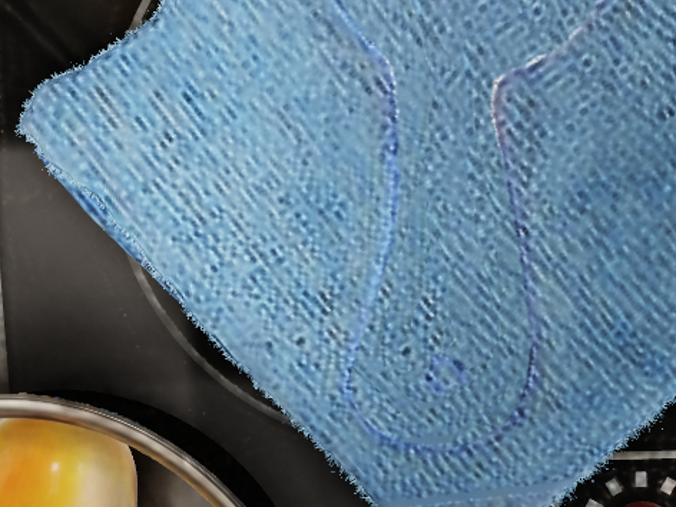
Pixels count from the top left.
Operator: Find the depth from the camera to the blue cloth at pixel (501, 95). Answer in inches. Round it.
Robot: 6
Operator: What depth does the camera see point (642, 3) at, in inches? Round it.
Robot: 6
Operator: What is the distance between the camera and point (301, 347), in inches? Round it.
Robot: 6
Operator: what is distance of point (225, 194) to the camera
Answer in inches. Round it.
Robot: 6
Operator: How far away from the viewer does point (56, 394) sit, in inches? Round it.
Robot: 6
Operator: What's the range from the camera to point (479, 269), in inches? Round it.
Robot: 6
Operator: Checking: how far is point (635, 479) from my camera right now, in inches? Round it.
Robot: 6
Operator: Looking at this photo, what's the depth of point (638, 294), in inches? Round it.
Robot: 6
